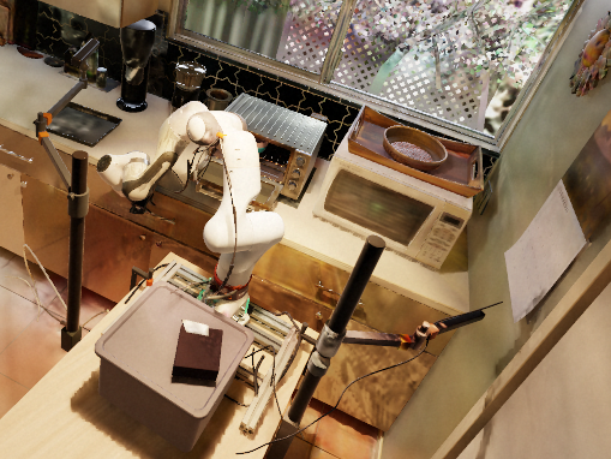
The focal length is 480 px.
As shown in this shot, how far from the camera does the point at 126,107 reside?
2.193 m

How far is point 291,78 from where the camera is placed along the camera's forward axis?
85.75 inches

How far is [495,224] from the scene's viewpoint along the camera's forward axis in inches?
75.17

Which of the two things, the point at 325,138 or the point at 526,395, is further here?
the point at 325,138

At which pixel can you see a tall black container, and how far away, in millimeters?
[137,41], 1964 millimeters

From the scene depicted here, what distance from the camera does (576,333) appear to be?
1.187 meters

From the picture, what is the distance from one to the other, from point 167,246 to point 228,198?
2.579 feet

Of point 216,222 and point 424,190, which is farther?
point 424,190

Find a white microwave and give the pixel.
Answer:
[417,230]

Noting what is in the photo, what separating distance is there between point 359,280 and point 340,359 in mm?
1224

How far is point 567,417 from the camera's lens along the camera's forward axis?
3.695 ft

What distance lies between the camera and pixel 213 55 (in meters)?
2.172

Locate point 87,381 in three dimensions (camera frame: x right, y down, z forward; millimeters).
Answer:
(-625, 418, 1391)

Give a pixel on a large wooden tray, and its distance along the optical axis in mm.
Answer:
[454, 177], 1919 mm

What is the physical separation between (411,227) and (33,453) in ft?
4.462

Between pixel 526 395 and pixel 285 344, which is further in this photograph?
pixel 285 344

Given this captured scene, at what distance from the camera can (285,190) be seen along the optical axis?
1985mm

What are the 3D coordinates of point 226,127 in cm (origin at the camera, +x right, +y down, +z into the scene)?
(-24.0, -30.7, 139.1)

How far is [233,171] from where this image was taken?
138.0 centimetres

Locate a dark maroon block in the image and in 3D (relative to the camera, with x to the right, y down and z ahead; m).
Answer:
[204, 347], at (-0.271, 0.296, 1.304)

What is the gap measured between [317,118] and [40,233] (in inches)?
57.19
